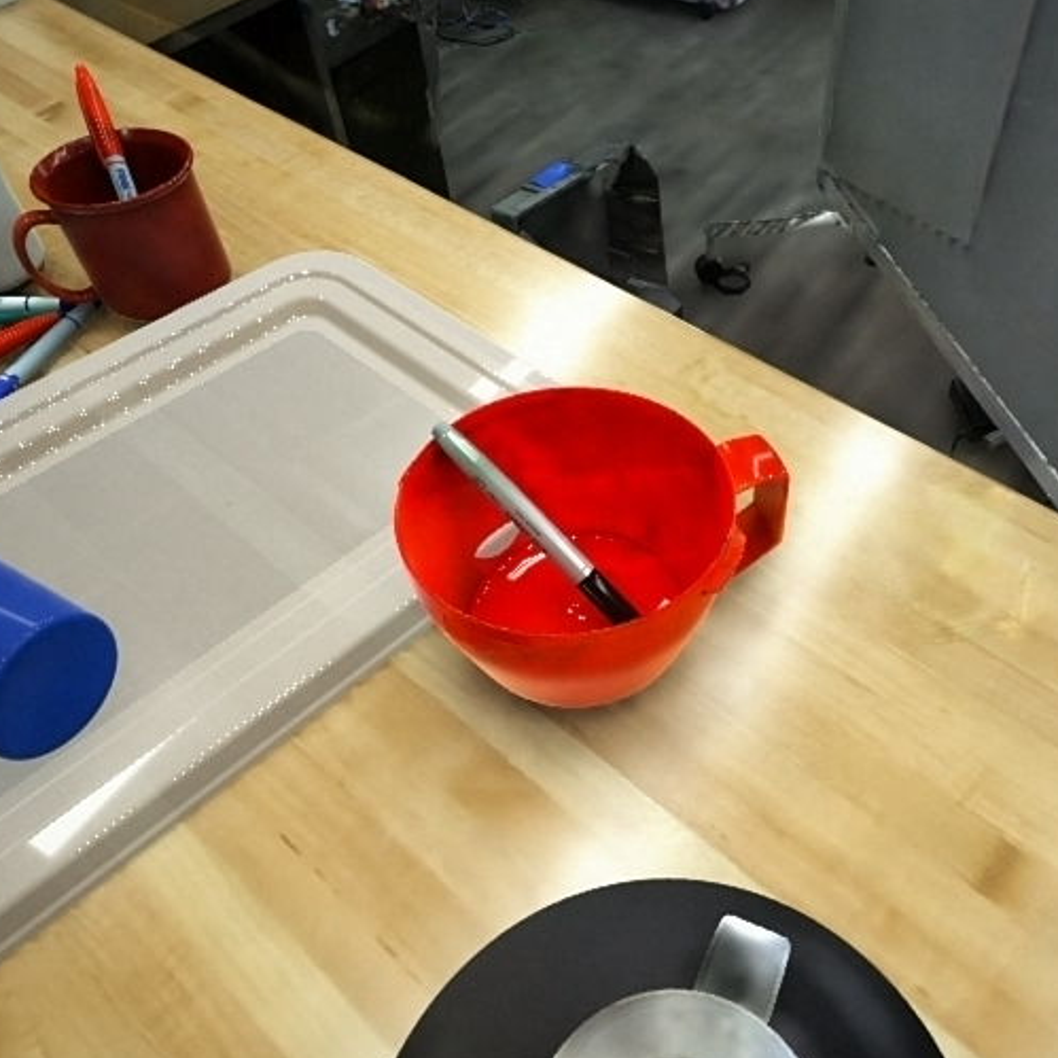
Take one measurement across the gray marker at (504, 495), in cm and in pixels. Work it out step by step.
Physical size ≈ 8.9 cm
Opposite edges: (434, 425), (586, 576)
Size in pixels = √((586 - 434)² + (576 - 425)²) = 214 px
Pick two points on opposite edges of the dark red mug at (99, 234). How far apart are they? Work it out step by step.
Physical size ≈ 10.9 cm
Opposite edges: (20, 262), (205, 199)
Size in pixels = √((205 - 20)² + (262 - 199)²) = 195 px
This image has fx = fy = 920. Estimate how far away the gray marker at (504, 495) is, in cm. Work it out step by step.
Depth = focal length · physical size / size in pixels = 920 · 8.9 / 214 = 38.3 cm
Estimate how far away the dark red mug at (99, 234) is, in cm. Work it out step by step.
Depth = focal length · physical size / size in pixels = 920 · 10.9 / 195 = 51.4 cm
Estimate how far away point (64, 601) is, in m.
0.37
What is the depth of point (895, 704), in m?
0.40
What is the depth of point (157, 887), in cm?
35.7
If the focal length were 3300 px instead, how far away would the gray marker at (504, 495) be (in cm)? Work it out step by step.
Depth = focal length · physical size / size in pixels = 3300 · 8.9 / 214 = 137.2 cm
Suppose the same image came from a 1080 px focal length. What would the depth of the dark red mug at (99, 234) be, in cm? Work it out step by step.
Depth = focal length · physical size / size in pixels = 1080 · 10.9 / 195 = 60.4 cm
